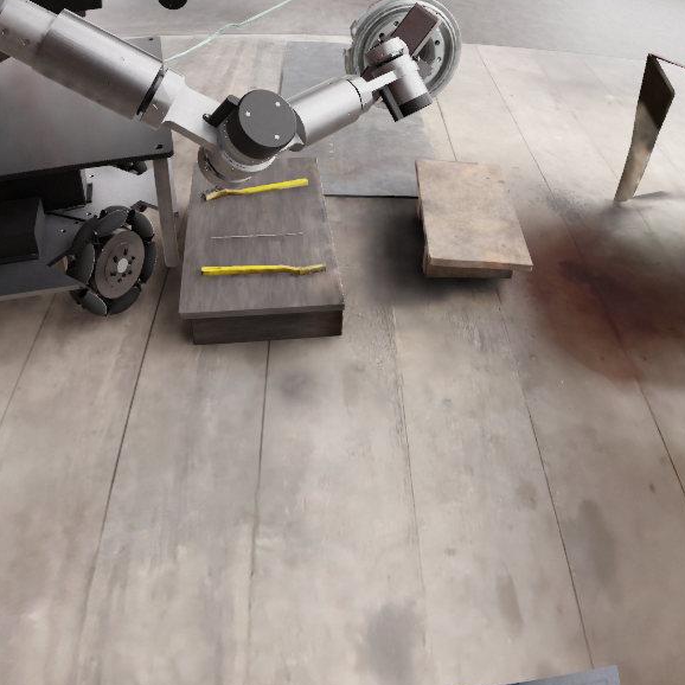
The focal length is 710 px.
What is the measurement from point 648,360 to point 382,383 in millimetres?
432

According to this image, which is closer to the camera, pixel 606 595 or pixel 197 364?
pixel 606 595

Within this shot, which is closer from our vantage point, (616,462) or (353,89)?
(353,89)

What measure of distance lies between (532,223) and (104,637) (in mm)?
1060

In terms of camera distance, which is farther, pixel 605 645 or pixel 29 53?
pixel 605 645

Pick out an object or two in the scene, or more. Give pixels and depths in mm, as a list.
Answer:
- wooden block stand [454, 196]: 1247 mm

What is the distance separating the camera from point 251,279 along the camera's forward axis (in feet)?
3.409

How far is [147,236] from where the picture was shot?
109.1 cm

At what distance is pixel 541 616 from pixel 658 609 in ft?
0.476

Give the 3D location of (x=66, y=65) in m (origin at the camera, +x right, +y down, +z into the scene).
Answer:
(-0.256, -0.246, 0.578)

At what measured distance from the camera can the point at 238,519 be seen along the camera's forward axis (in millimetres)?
835

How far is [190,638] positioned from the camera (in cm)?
71.5

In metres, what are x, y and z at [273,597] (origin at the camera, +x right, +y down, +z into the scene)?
(-0.080, 0.286, 0.758)

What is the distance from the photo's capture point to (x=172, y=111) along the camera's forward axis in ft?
2.097

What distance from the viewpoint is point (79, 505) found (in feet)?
2.739

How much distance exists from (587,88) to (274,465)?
1.604 metres

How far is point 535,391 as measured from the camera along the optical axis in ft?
3.296

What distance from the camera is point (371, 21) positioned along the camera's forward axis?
1.061 metres
